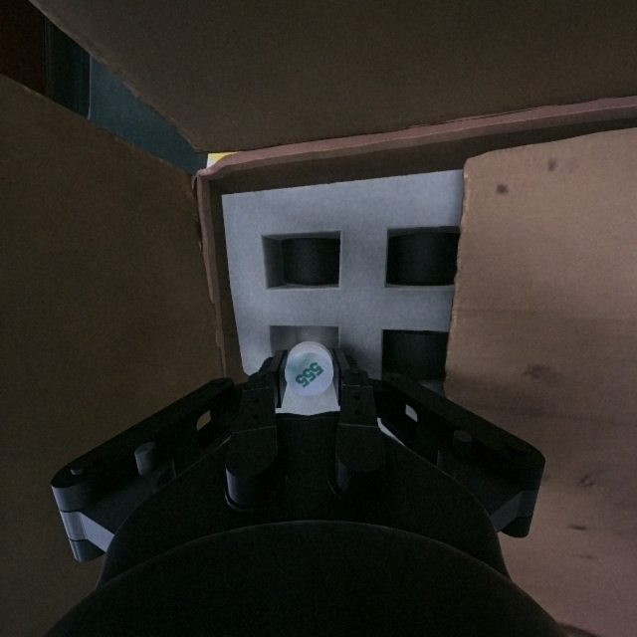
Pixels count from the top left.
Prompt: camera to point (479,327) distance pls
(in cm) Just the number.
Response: 12.5

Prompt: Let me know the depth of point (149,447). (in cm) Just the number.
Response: 6.5

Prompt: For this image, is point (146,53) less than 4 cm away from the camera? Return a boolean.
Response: false

